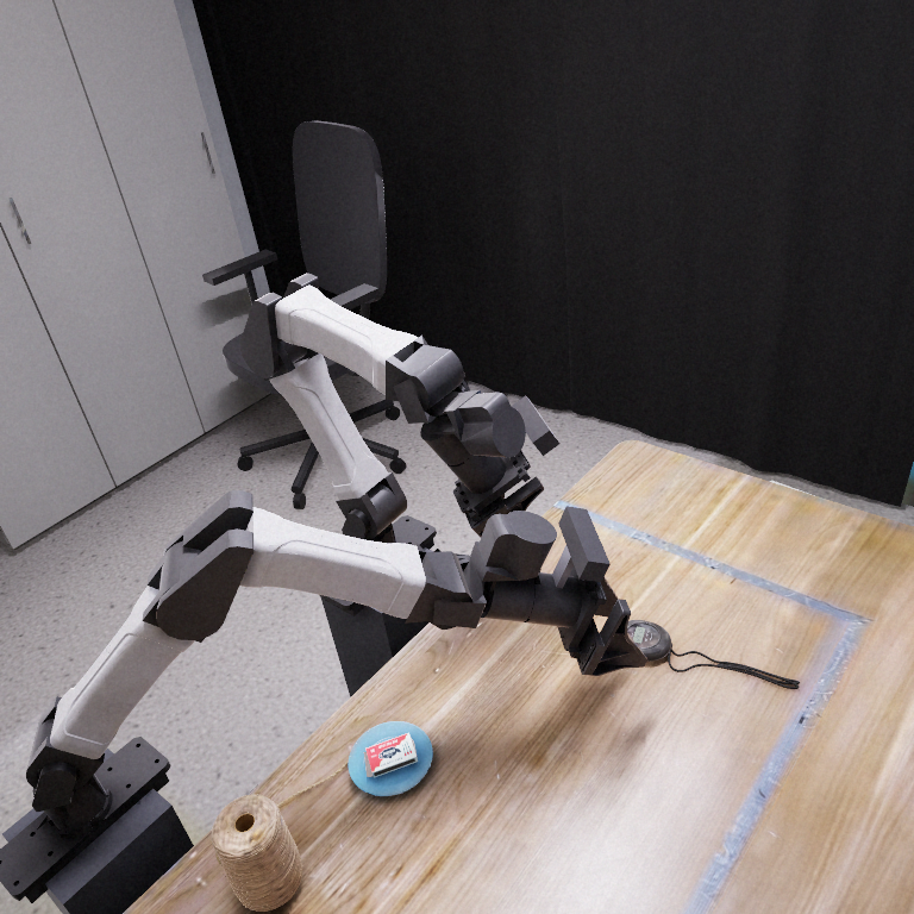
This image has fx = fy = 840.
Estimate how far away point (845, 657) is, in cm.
102.6
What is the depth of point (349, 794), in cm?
95.5
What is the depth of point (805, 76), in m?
2.030
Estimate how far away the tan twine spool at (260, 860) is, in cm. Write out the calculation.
Real size ≈ 11.9 cm
Edge pixels: (232, 801), (282, 905)
Size in pixels = √((282 - 232)² + (905 - 801)²) = 115 px
Depth = focal length × real size / size in pixels = 840 × 11.9 / 115 = 86.9 cm
